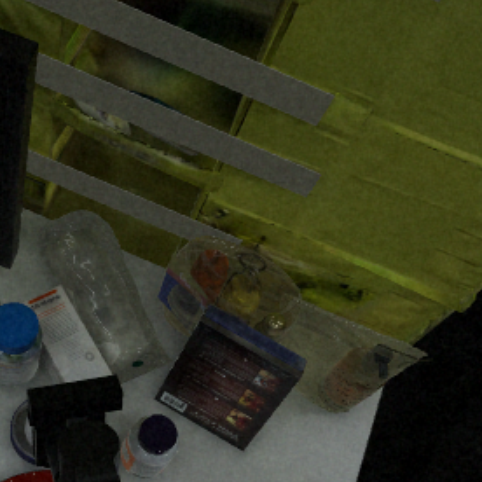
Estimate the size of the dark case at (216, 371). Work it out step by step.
Physical size ≈ 13.7 cm
Edge pixels: (181, 351), (277, 407)
Size in pixels = √((277 − 181)² + (407 − 351)²) = 111 px
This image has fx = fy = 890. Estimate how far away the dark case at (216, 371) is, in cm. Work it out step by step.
Distance = focal length × physical size ÷ size in pixels = 890 × 13.7 ÷ 111 = 109.8 cm
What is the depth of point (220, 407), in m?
1.15
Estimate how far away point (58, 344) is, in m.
1.14
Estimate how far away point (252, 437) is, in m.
1.16
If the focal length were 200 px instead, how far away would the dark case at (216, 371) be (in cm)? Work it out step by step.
Distance = focal length × physical size ÷ size in pixels = 200 × 13.7 ÷ 111 = 24.7 cm
